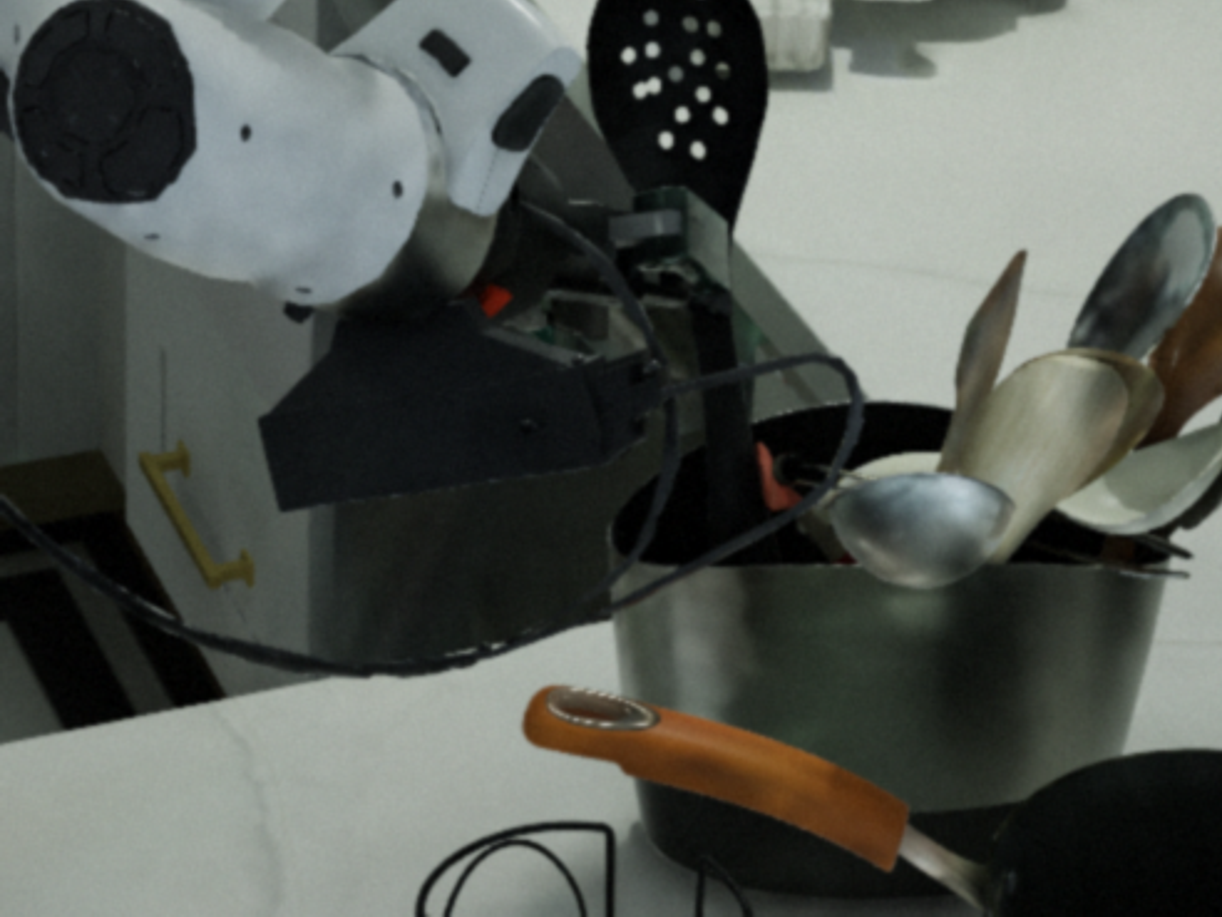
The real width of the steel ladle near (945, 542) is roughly 0.2 ft.
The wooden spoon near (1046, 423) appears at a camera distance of 6.3 ft.
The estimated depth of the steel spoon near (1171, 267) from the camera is 6.7 ft.
